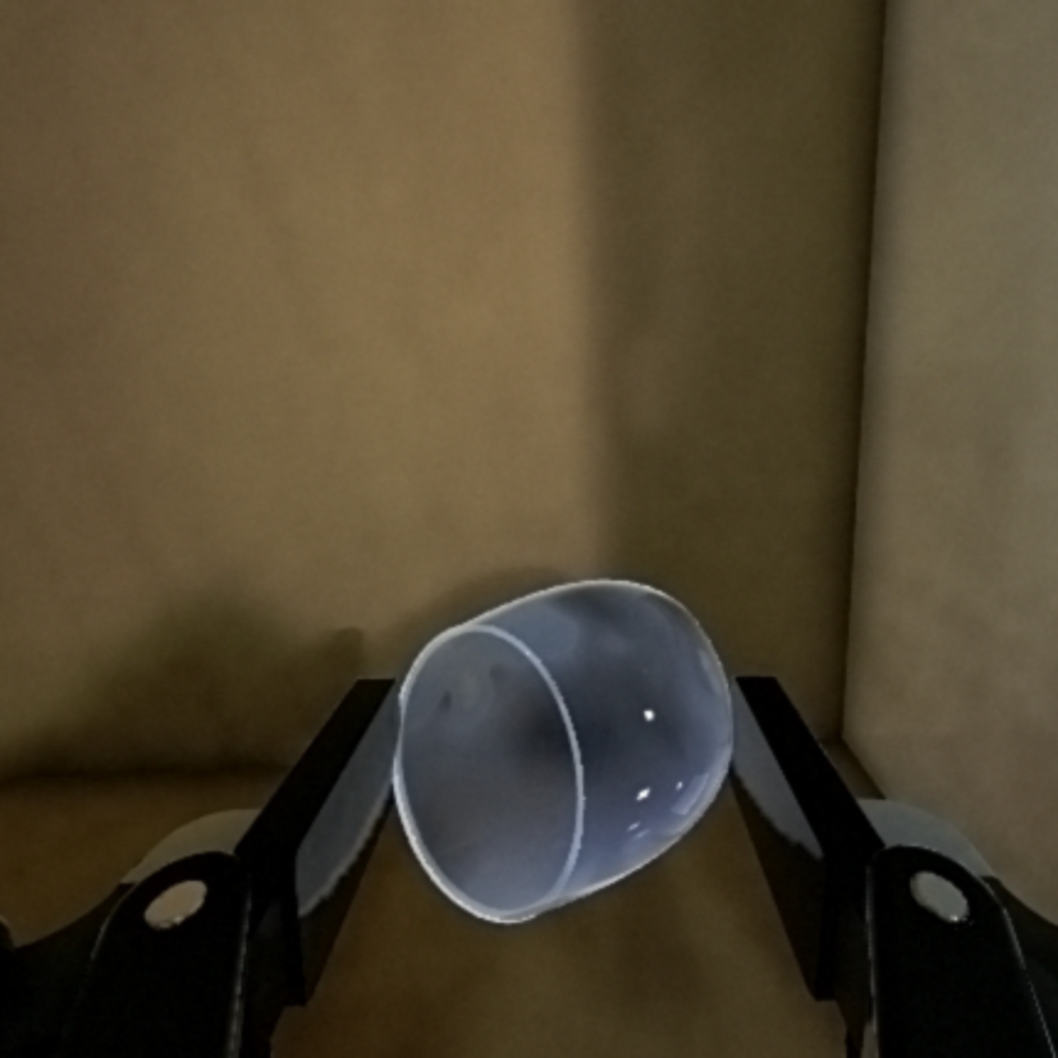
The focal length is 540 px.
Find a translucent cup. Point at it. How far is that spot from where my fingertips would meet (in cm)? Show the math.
Where the fingertips would meet: at (568, 710), depth ≈ 10.2 cm
Translucent cup: at (530, 749), depth ≈ 8.1 cm
Ahead = object depth - fingertip depth = 8.1 - 10.2 = -2.1 cm
Right of the fingertips ≈ -0.5 cm
Down from the fingertips ≈ -0.3 cm
Distance = sqrt(ahead^2 + right^2 + down^2) = sqrt((-2.1)^2 + (-0.5)^2 + (-0.3)^2) = 2.2 cm
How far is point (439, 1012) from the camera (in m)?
0.10
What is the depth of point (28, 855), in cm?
13.0
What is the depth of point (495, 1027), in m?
0.09
